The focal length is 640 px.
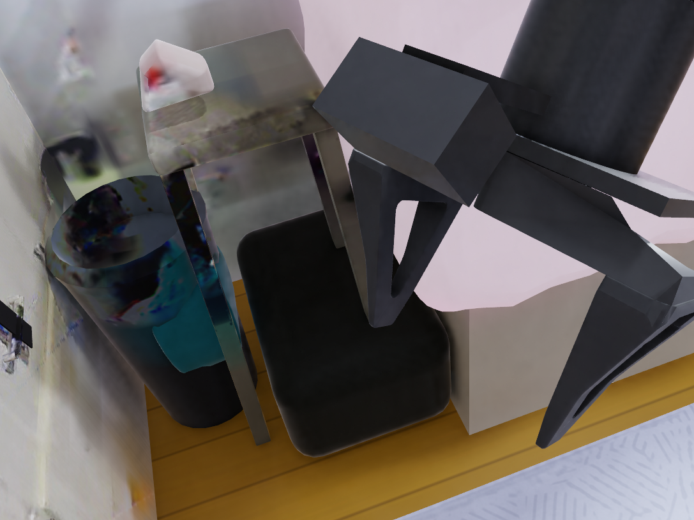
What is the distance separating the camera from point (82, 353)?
3.440 feet

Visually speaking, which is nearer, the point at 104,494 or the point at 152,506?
the point at 104,494

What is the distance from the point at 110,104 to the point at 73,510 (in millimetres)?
716

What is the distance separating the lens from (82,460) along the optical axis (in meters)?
0.911

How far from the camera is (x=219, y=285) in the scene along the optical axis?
95.2 cm

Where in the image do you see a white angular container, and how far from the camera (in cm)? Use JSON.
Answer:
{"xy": [167, 83], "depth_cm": 76.1}

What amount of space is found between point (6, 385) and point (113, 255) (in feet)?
1.194

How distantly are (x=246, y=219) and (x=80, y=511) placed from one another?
755 millimetres

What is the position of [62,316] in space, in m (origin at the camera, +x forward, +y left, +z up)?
(1.007, 0.445, -0.089)

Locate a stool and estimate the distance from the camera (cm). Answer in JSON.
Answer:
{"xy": [253, 90], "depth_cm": 84.2}

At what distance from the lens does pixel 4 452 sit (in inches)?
27.63

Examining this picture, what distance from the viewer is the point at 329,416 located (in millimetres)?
1098

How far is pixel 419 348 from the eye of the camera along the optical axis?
1075 millimetres

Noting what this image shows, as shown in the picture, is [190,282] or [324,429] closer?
[190,282]

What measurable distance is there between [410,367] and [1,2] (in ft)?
2.930

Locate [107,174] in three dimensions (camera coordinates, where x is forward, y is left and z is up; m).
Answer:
(1.286, 0.480, 0.172)

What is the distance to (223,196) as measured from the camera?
1405 millimetres

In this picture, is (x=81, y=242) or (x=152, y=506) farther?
(x=152, y=506)

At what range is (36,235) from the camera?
1006mm
